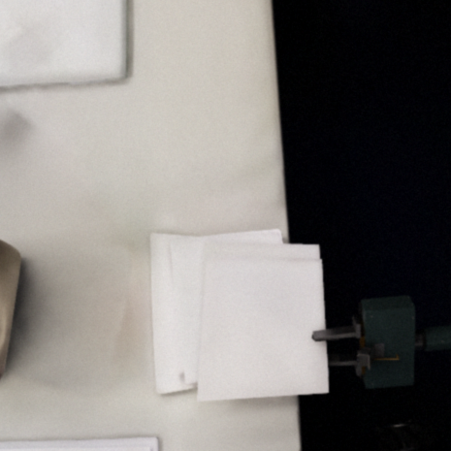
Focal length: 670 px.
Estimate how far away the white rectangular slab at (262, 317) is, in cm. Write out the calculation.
Physical size: about 23.9 cm
Opposite edges: (262, 256), (262, 397)
Apparent size = 397 - 256 = 141 px
Distance from the camera = focal length * physical size / apparent size = 670 * 23.9 / 141 = 113.6 cm
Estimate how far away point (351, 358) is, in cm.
113.8
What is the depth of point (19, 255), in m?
1.18
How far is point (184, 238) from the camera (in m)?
1.21
